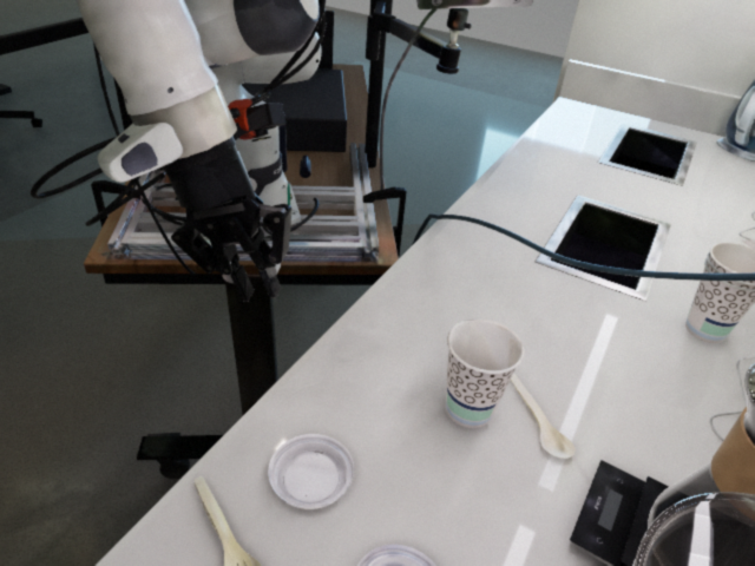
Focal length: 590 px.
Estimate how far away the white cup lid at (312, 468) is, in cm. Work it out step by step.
True span ≈ 9.0 cm
Edge pixels: (282, 499), (339, 442)
Apparent span = √((339 − 282)² + (499 − 442)²) = 81 px
Distance from the camera = focal length × true span ÷ apparent span = 590 × 9.0 ÷ 81 = 65.6 cm
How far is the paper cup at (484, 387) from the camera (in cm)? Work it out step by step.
True span ≈ 13.1 cm
Edge pixels: (484, 425), (486, 319)
Apparent span = √((486 − 484)² + (425 − 319)²) = 106 px
Distance from the camera = focal length × true span ÷ apparent span = 590 × 13.1 ÷ 106 = 72.9 cm
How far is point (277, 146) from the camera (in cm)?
107.7
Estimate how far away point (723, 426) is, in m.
0.758
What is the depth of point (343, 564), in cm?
58.2
